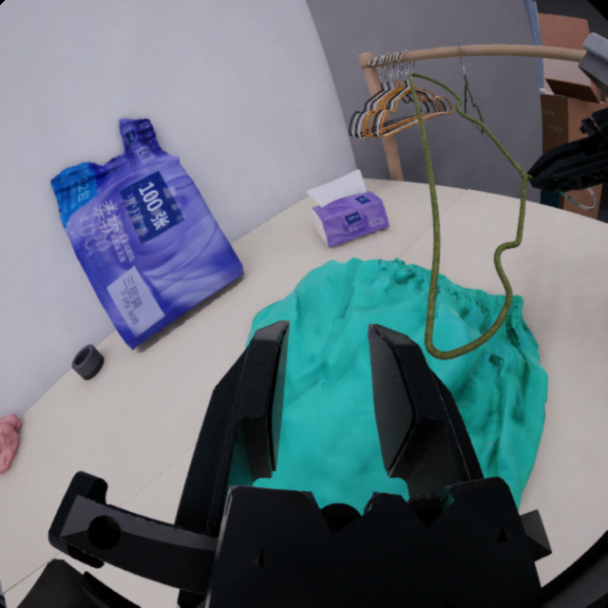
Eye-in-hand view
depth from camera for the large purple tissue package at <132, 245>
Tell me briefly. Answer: 40.9 cm.
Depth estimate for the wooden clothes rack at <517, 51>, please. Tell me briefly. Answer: The camera is 28.8 cm from the wooden clothes rack at <517, 51>.
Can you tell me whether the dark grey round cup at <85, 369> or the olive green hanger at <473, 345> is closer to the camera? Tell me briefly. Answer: It looks like the olive green hanger is nearer.
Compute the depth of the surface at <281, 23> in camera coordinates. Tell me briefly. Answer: 51.9 cm.
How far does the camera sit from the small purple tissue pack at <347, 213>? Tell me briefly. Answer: The camera is 49.2 cm from the small purple tissue pack at <347, 213>.
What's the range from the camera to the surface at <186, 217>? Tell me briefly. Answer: The camera is 44.9 cm from the surface at <186, 217>.
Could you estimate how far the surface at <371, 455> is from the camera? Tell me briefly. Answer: Looks like 22.4 cm.
